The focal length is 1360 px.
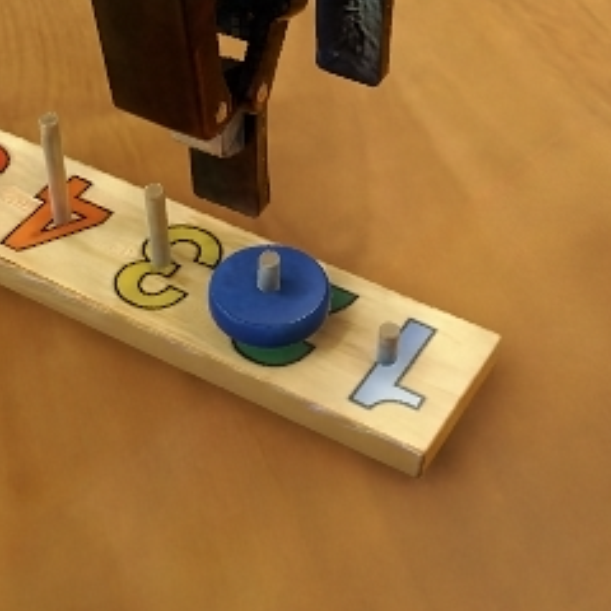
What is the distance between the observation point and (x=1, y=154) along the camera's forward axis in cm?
47.9

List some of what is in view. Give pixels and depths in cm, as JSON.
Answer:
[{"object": "wooden peg board", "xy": [115, 278], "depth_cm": 43.6}, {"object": "blue ring", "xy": [235, 304], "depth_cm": 41.5}]

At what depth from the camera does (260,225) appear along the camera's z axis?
47.3 centimetres

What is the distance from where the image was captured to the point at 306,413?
0.406 m

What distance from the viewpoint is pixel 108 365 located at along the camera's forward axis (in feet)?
1.397

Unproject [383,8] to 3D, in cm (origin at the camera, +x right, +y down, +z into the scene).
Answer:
(2.2, -8.5, 39.0)

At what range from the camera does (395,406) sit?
0.402 meters

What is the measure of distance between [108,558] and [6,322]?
3.91 inches

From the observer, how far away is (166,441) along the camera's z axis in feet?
1.329

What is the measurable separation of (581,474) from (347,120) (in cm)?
17.6

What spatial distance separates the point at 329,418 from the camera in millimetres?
402

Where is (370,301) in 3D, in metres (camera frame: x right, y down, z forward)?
(0.020, -0.001, 0.432)

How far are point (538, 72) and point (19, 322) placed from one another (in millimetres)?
231

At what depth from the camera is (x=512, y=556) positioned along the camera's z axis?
38.1cm
